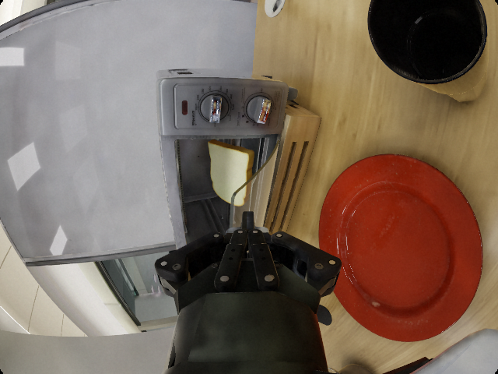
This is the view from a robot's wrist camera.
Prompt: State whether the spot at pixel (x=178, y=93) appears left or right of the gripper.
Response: left

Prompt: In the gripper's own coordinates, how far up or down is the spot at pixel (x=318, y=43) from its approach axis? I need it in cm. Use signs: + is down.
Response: -23

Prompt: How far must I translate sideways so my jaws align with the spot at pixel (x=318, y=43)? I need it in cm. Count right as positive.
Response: 12

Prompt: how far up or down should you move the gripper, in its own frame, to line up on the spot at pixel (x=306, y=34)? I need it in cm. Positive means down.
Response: -25

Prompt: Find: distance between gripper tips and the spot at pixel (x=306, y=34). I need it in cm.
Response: 33

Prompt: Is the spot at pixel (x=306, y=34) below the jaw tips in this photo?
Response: no

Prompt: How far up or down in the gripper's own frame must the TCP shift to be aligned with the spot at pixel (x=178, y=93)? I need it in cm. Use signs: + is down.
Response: -13

